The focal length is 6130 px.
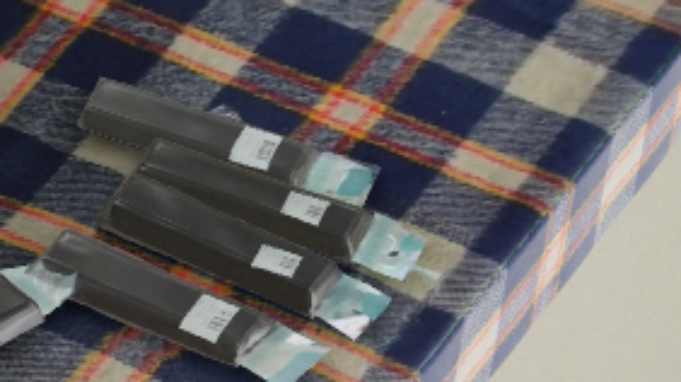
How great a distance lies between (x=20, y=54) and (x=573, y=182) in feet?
1.369

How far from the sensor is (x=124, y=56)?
4521mm

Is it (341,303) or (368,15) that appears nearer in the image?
(341,303)

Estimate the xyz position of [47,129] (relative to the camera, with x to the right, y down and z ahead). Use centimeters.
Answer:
(-21.3, -4.5, 444.5)

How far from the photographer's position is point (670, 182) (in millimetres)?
4818

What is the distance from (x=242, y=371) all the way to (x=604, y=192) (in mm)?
413

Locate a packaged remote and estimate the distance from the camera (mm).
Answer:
(196, 240), 4333 mm

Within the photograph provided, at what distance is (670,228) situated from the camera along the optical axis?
4877mm

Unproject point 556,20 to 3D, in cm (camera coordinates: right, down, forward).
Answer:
(16.3, -12.8, 461.9)

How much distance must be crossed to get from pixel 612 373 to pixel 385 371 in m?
0.630

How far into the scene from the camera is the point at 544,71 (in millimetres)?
4569

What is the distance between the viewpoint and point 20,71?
14.740ft

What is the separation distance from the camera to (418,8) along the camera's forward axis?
181.51 inches

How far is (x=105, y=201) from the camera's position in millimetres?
4391

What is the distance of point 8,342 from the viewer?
167.82 inches

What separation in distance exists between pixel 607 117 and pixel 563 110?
3.3cm
